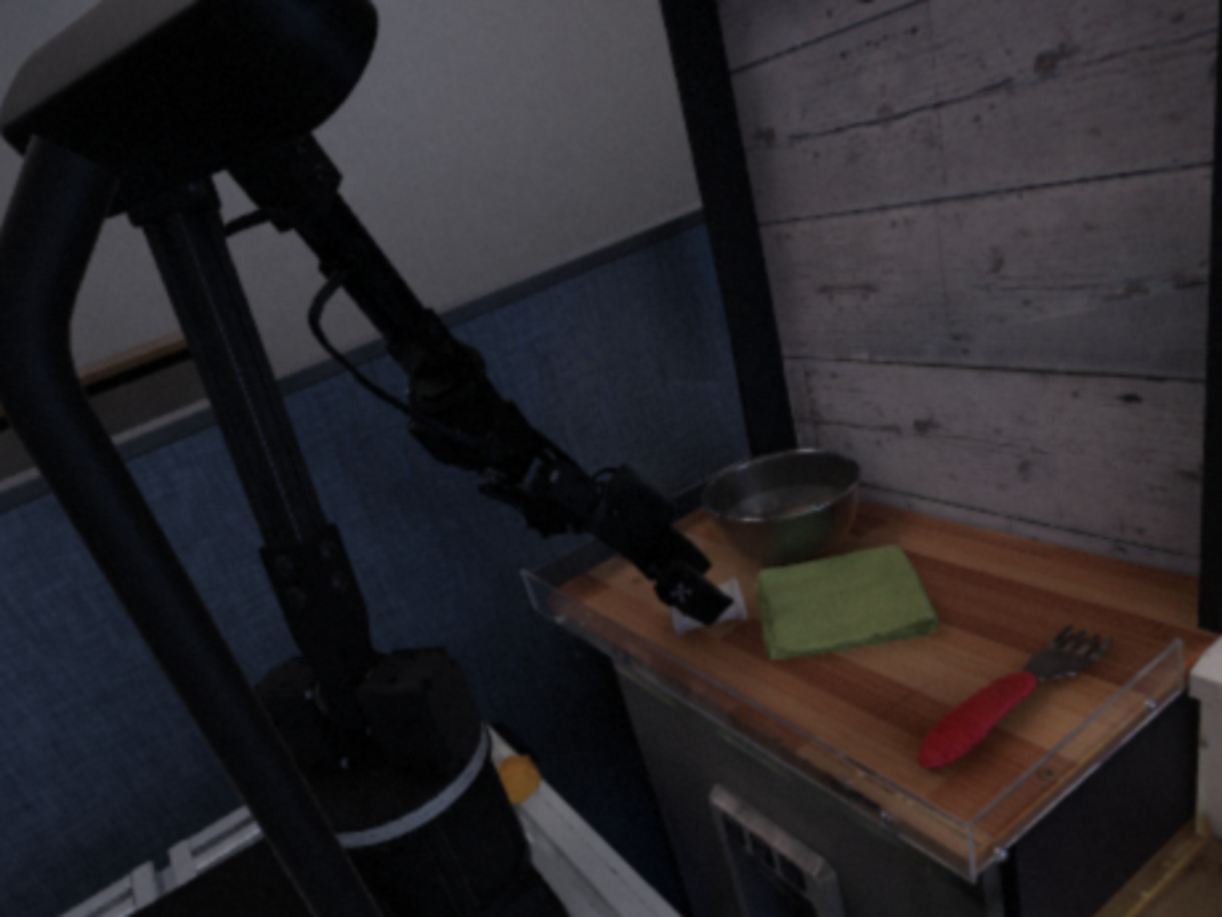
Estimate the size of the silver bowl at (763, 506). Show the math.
Actual size ~ 11.7 cm
Edge pixels: (703, 506), (855, 506)
Apparent size = 855 - 703 = 152 px
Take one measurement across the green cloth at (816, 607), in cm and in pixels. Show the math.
Actual size ~ 10.5 cm
Edge pixels: (759, 619), (923, 587)
Apparent size = sqrt((923 - 759)**2 + (619 - 587)**2) = 167 px
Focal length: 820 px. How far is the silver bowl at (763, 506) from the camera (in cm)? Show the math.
Distance = focal length * actual size / apparent size = 820 * 11.7 / 152 = 63.1 cm
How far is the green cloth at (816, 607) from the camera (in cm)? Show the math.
Distance = focal length * actual size / apparent size = 820 * 10.5 / 167 = 51.6 cm
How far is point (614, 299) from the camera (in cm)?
73.7
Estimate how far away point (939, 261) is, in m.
0.521
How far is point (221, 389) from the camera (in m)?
0.323
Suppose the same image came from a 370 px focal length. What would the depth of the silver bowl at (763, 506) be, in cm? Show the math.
Distance = focal length * actual size / apparent size = 370 * 11.7 / 152 = 28.5 cm
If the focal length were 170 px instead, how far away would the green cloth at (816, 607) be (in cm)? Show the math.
Distance = focal length * actual size / apparent size = 170 * 10.5 / 167 = 10.7 cm
